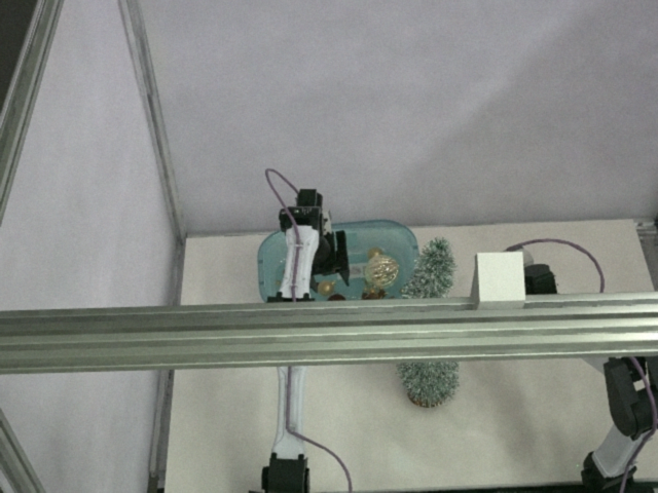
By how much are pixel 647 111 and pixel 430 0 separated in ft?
1.931

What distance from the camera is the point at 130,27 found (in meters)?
1.987

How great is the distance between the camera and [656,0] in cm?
202.9

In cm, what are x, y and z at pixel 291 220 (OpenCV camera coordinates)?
(-7.5, -5.2, 200.2)

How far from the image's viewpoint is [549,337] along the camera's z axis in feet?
3.427

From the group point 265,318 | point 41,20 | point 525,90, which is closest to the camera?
point 265,318

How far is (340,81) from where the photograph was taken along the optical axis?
2176mm

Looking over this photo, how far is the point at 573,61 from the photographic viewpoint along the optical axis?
7.027ft

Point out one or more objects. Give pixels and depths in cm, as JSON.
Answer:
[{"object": "striped ball ornament", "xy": [377, 265], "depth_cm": 231.5}]

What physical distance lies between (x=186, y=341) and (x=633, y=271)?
156.8 cm

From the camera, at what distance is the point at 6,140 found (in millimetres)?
1280

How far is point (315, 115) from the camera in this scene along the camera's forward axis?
224.8 centimetres

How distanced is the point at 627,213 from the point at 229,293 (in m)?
1.002

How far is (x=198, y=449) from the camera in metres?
2.108

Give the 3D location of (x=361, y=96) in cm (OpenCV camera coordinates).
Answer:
(7.1, -33.0, 220.7)

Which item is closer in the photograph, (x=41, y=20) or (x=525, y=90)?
(x=41, y=20)

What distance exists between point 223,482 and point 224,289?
0.507 m
